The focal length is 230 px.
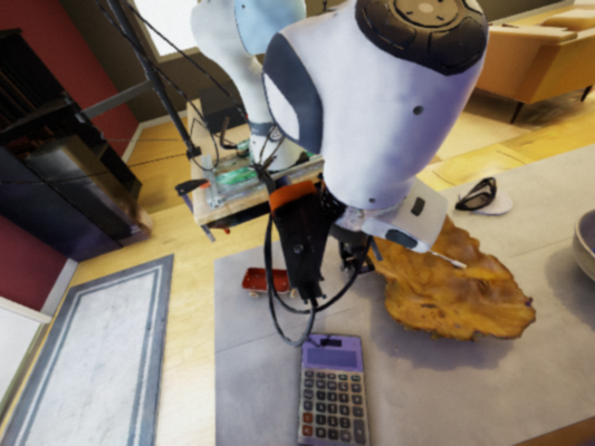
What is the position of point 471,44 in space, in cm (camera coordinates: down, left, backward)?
(-8.7, -8.4, -11.4)

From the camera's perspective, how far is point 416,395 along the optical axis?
343 millimetres

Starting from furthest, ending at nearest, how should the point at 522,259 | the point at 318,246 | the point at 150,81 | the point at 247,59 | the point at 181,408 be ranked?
the point at 181,408
the point at 150,81
the point at 247,59
the point at 522,259
the point at 318,246

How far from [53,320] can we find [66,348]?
0.984ft

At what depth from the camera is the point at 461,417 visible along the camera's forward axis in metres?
0.322

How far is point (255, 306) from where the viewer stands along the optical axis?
1.546ft

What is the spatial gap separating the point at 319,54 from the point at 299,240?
0.165 metres

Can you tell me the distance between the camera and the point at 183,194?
672mm

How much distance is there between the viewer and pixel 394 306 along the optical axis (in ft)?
1.295

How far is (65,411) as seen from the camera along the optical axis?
1025 millimetres

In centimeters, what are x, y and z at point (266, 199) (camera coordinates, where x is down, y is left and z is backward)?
(-7.4, 10.2, -70.6)

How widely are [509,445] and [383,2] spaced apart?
19.28 inches

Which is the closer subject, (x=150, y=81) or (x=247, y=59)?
(x=247, y=59)

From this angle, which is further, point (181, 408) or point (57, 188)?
point (57, 188)

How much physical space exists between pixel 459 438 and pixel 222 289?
45.4 cm

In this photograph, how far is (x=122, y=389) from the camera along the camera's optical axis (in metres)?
1.059

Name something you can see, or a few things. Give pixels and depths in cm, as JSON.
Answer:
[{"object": "floor mat", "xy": [60, 398], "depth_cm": 106.6}, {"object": "black sunglasses", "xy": [470, 202], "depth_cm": 54.1}, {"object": "calculator", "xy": [345, 422], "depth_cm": 32.1}, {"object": "large black box", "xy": [113, 217], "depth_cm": 155.3}, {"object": "white round coaster", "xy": [501, 197], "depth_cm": 56.6}]

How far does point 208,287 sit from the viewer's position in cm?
139.4
